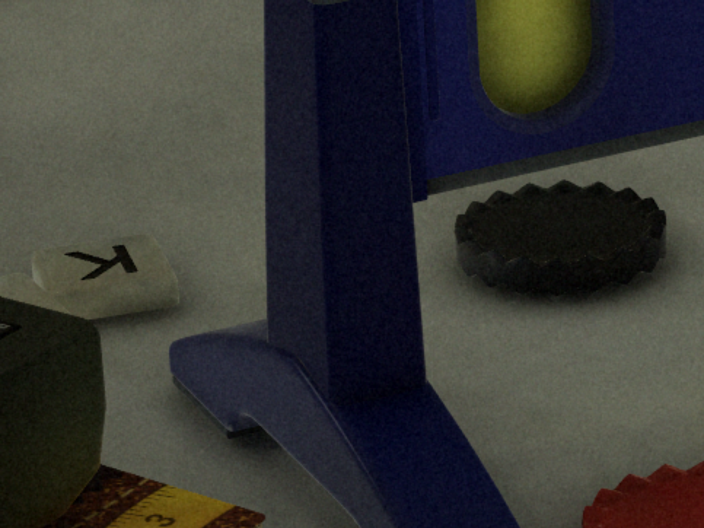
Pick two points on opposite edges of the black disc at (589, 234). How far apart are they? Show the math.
Real size ≈ 3.2 cm
Opposite edges: (455, 246), (666, 228)
Apparent size = √((666 - 455)² + (246 - 228)²) = 212 px
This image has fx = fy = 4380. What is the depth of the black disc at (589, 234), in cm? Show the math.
Distance from the camera = focal length × real size / apparent size = 4380 × 3.2 / 212 = 66.1 cm
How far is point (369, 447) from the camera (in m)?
0.569
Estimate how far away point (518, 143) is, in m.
0.577
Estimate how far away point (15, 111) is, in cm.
73.9
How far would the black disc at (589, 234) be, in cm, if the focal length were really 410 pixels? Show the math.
Distance from the camera = focal length × real size / apparent size = 410 × 3.2 / 212 = 6.2 cm
